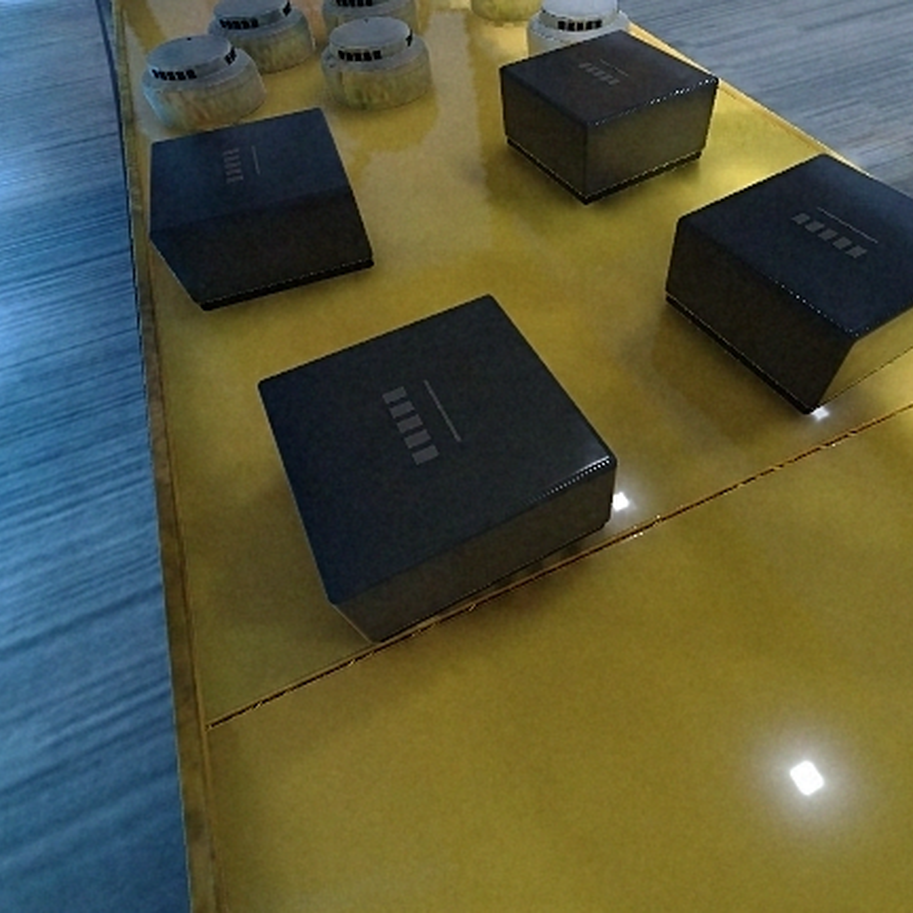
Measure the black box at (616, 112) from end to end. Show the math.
Physical span ≈ 15.5 cm
Opposite edges: (510, 145), (718, 81)
Span in pixels = sqrt((718 - 510)^2 + (145 - 81)^2) = 218 px
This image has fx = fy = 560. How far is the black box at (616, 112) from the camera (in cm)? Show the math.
Distance = focal length * physical span / span in pixels = 560 * 15.5 / 218 = 39.8 cm
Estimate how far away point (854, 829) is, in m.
0.185
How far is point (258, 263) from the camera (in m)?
0.332
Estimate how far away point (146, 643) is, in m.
0.454
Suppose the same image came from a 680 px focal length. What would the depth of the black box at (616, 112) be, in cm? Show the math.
Distance = focal length * physical span / span in pixels = 680 * 15.5 / 218 = 48.3 cm
